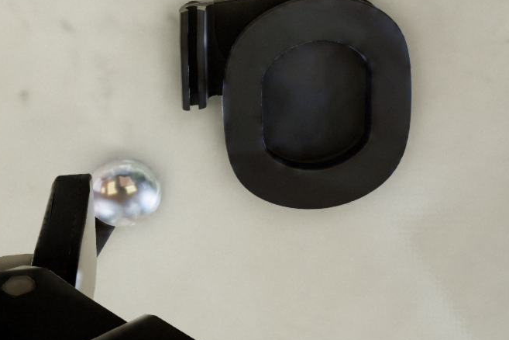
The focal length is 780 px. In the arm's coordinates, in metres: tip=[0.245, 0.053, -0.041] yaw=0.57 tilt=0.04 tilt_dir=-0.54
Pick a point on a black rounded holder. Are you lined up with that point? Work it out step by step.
Black rounded holder: at (333, 116)
Where the gripper would land: (249, 90)
Error right in the picture ≈ 0.025 m
Error up in the picture ≈ -0.011 m
Picture right, in the arm's axes = (cos(yaw), sin(yaw)) = (cos(0.57), sin(0.57)) = (0.842, 0.540)
Picture up, in the arm's axes = (-sin(yaw), cos(yaw)) = (-0.540, 0.842)
Move = error right · picture right + error up · picture up = 0.025 · (0.842, 0.540) + (-0.011) · (-0.540, 0.842) = (0.027, 0.004) m
Target = tip + move = (0.245, 0.053) + (0.027, 0.004) = (0.272, 0.057) m
Distance to move = √(0.027² + 0.004²) = 0.027 m
Lined up (within 0.02 m)? 0.027 ≥ 0.02, so no
